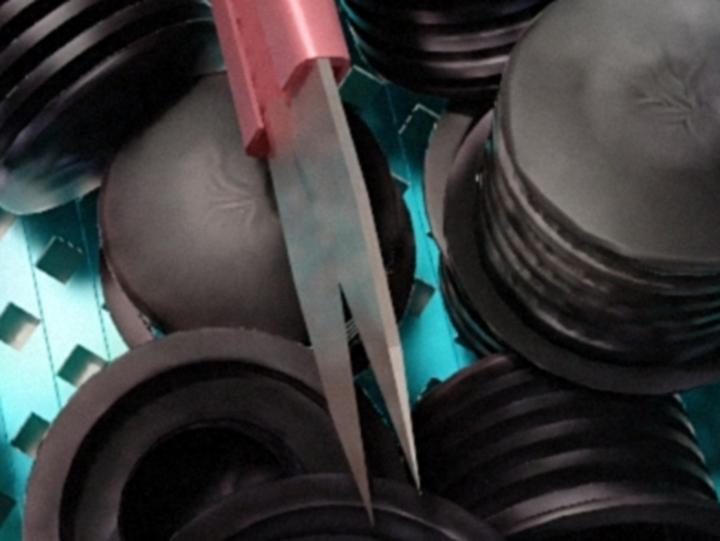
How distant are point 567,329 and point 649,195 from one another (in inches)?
0.78

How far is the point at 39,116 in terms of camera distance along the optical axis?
0.14 m

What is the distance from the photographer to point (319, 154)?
0.404 ft

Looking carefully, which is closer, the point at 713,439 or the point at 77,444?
the point at 77,444

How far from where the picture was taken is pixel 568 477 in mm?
131

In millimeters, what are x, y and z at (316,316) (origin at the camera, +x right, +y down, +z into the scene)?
(-4, 4, 129)

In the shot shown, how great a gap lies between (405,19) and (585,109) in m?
0.03

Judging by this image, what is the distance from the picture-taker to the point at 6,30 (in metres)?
0.14

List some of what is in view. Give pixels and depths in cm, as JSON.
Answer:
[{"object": "bellows", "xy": [600, 153], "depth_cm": 12.0}]

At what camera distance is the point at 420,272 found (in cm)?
17.0

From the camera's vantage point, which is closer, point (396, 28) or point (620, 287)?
point (620, 287)

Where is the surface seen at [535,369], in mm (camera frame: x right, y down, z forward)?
(18, 10, 138)

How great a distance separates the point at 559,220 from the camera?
119mm

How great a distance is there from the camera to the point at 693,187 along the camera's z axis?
0.12 metres

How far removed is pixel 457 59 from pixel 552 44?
0.02 metres

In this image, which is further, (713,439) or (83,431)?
(713,439)

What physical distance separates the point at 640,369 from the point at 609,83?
0.098 ft

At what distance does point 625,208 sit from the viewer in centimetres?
11.8
